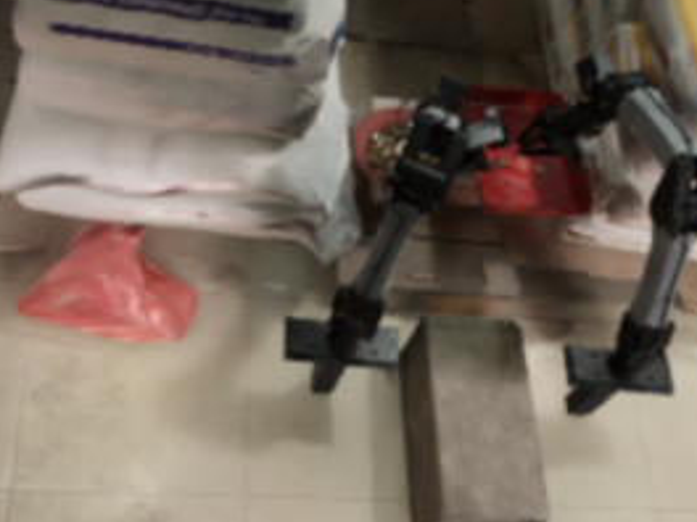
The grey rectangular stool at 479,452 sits 1.68 m from the camera.
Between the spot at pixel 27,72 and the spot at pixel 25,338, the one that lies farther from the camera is the spot at pixel 25,338.
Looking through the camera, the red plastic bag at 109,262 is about 1.73 m away.
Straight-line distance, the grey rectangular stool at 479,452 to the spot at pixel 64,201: 0.89 m.
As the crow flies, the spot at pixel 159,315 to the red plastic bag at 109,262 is 0.14 m.
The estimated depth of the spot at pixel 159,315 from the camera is 1.79 m.
